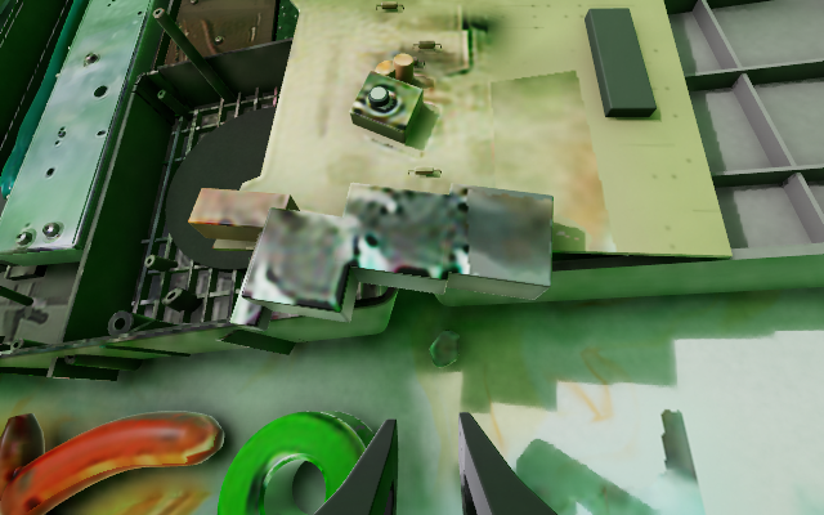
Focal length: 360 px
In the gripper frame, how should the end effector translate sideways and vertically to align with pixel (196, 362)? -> 9.8 cm left and 1.1 cm down.
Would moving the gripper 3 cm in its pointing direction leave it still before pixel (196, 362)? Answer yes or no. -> Yes.
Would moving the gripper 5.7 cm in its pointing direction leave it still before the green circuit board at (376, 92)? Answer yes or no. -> No.
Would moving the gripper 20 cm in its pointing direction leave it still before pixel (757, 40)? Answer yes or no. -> No.
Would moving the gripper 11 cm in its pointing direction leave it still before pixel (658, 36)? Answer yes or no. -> No.
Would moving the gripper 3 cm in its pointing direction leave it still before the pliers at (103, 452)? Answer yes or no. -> No.
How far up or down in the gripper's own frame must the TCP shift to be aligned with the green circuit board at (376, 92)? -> 9.3 cm up.
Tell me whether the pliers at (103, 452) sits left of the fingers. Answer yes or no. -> Yes.
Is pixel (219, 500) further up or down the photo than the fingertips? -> Down.
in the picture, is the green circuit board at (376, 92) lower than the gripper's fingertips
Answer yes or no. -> No.
